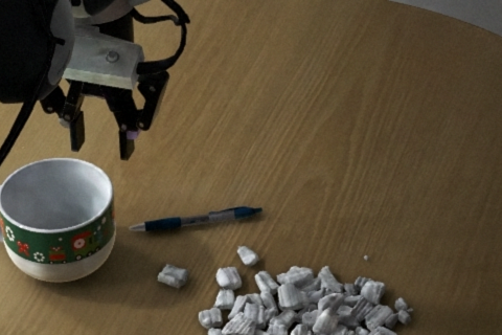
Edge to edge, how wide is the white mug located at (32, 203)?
0.13m

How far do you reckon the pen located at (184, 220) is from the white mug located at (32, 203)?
0.16m

